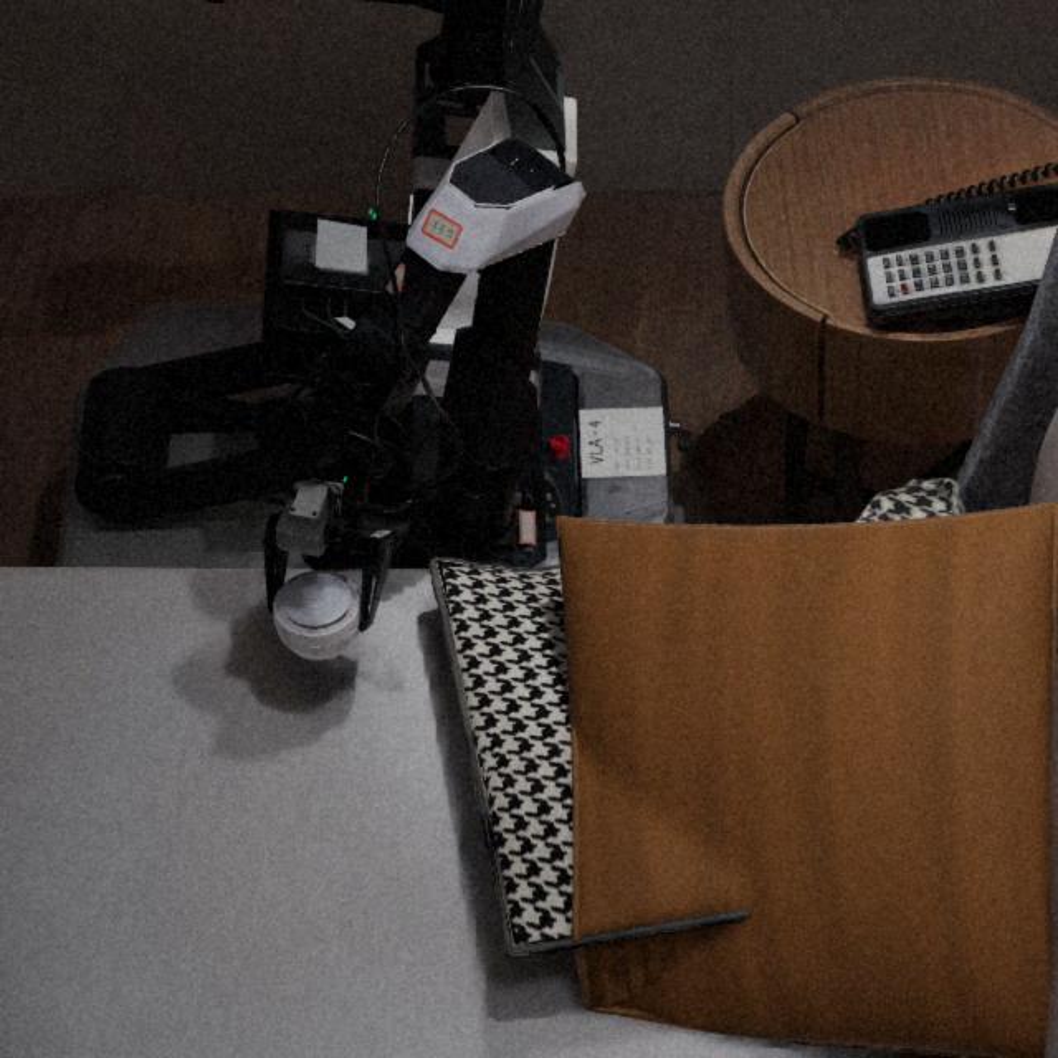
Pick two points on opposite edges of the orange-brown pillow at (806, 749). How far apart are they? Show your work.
True span ≈ 43.0 cm
Edge pixels: (806, 524), (806, 1046)
Span in pixels = 1046 − 524 = 522 px
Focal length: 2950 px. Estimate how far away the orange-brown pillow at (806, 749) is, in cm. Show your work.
Distance = focal length × true span ÷ span in pixels = 2950 × 43.0 ÷ 522 = 243.0 cm
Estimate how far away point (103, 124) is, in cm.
394.5
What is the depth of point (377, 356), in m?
2.538
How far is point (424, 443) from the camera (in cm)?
296.5
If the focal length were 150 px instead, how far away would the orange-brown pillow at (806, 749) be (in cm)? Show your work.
Distance = focal length × true span ÷ span in pixels = 150 × 43.0 ÷ 522 = 12.4 cm
